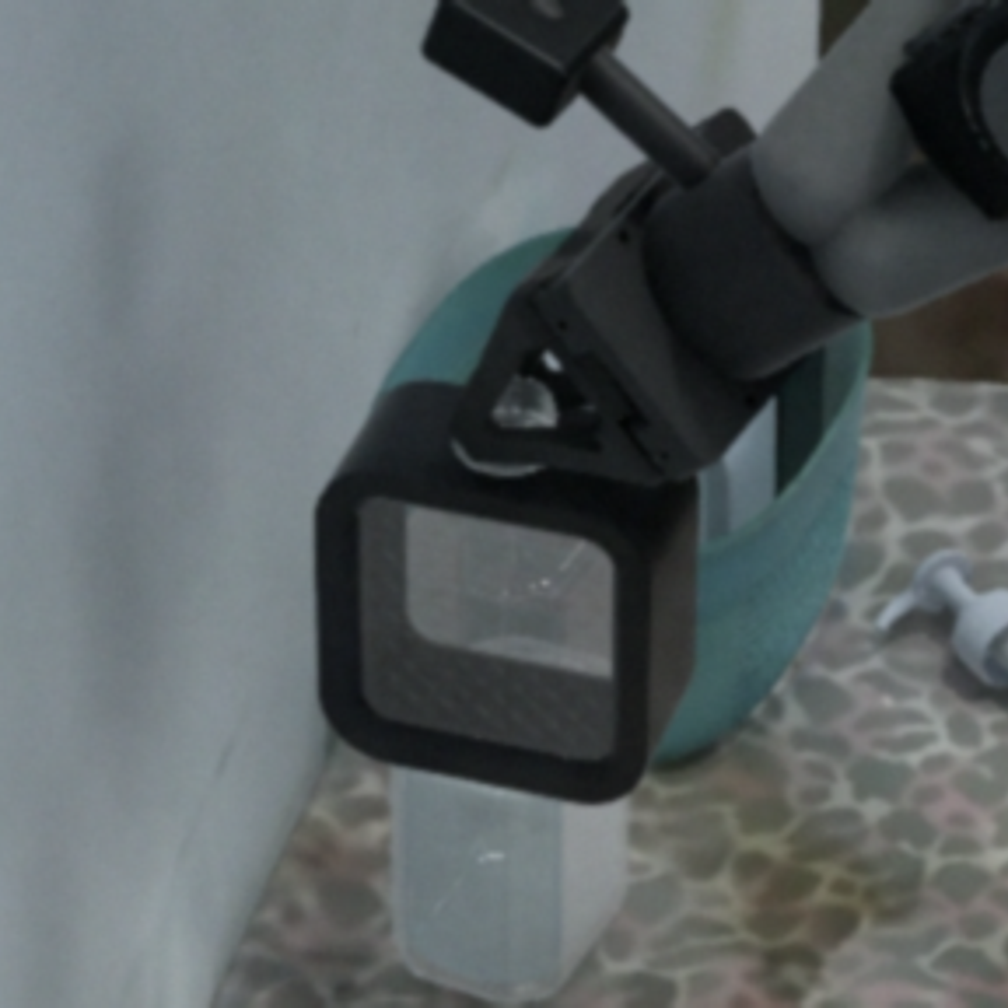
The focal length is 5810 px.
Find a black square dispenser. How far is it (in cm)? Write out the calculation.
Location: (544, 680)
Endpoints: (315, 551), (696, 631)
Span in pixels = sqrt((696 - 315)^2 + (631 - 551)^2) = 389 px
Actual span: about 11.4 cm
Depth = focal length * actual span / span in pixels = 5810 * 11.4 / 389 = 170.3 cm
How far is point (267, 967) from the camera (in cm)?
192.5
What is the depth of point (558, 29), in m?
1.558
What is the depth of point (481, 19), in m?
1.552
